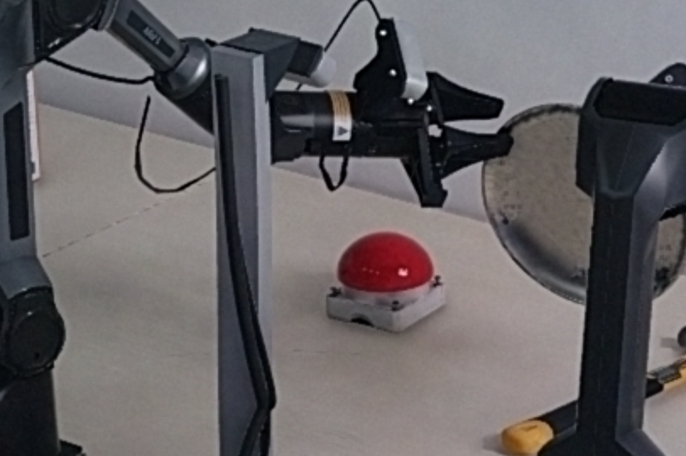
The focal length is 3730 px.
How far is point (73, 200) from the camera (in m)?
3.778
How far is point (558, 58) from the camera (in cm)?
356.7
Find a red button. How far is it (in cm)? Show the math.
Location: (391, 264)
Edge pixels: (336, 269), (444, 293)
Size in pixels = sqrt((444 - 336)^2 + (293 - 269)^2) = 111 px
Actual size ≈ 10.6 cm
Depth = focal length * actual size / size in pixels = 3730 * 10.6 / 111 = 356.2 cm
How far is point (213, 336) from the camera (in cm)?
345.3
